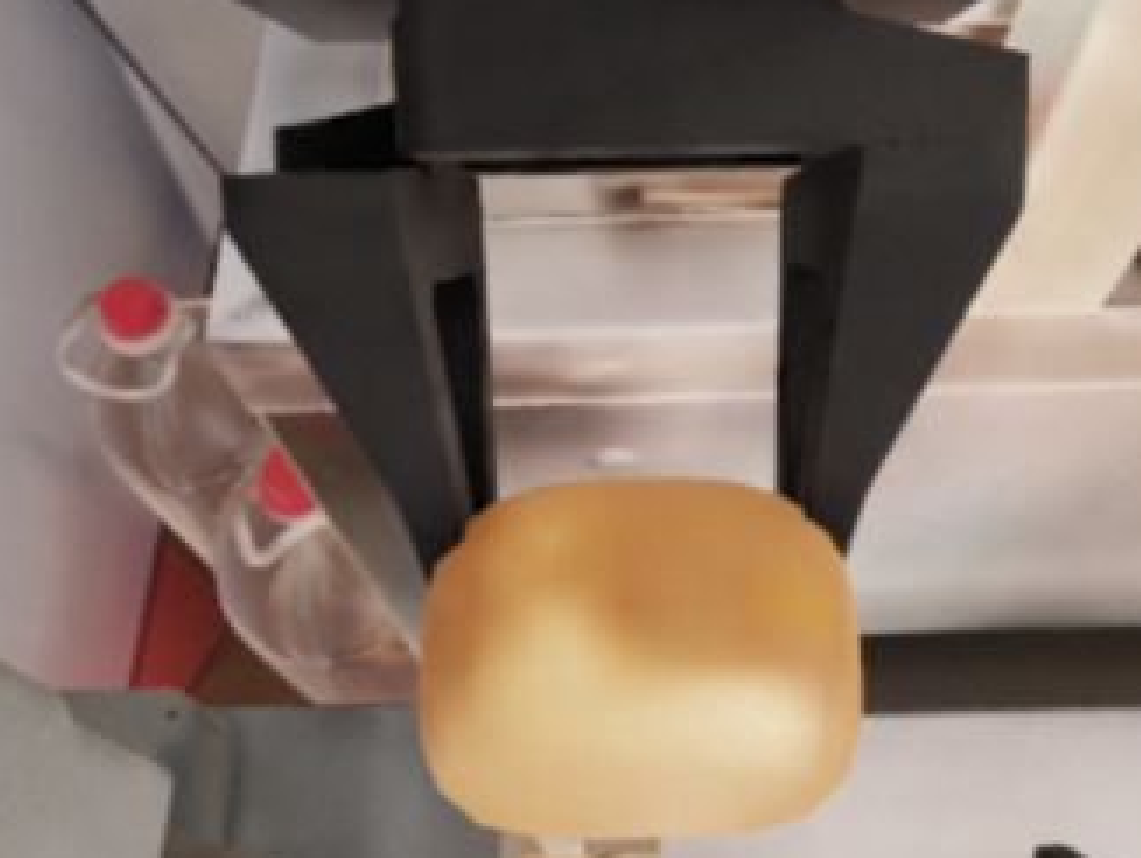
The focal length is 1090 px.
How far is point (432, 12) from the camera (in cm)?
11.7
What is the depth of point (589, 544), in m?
0.138
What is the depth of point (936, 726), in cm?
58.9
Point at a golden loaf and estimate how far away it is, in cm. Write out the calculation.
Location: (729, 660)
Edge pixels: (420, 658), (861, 658)
Size in the image = 861 - 420 = 441 px
Actual size: about 5.5 cm
Distance from the camera = focal length * actual size / size in the image = 1090 * 5.5 / 441 = 13.6 cm
